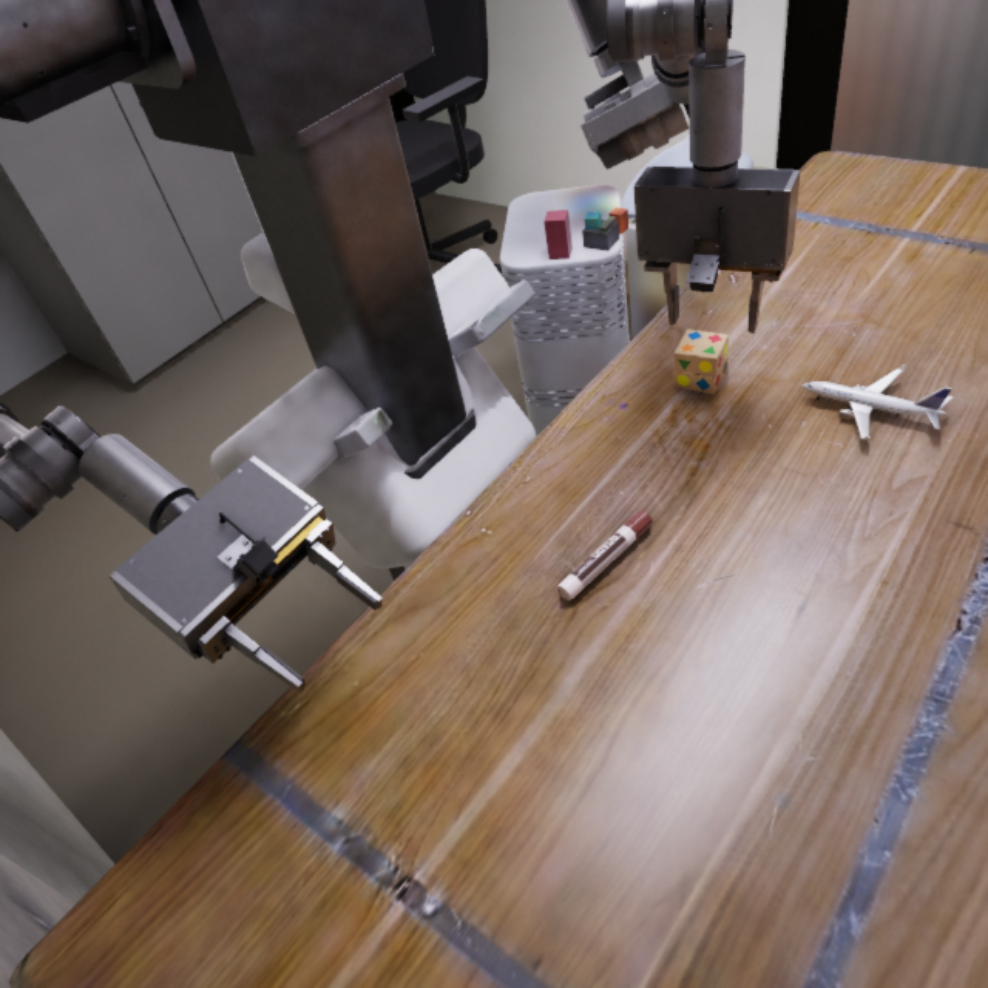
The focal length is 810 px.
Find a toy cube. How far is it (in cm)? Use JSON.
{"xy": [692, 369], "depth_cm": 93.0}
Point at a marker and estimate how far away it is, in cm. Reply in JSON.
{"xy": [616, 544], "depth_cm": 78.2}
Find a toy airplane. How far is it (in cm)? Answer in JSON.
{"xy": [857, 395], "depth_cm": 86.5}
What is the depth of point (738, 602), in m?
0.733
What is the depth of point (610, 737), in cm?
66.3
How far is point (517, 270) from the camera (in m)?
1.763
